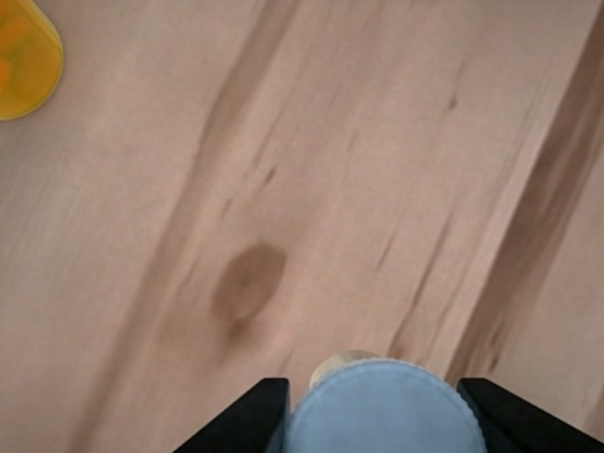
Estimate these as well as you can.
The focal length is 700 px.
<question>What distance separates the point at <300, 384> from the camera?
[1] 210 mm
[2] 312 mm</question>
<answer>1</answer>
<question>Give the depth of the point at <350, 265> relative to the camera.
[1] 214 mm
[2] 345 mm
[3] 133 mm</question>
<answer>1</answer>
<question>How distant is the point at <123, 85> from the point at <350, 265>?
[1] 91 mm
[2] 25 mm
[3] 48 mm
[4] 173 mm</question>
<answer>1</answer>
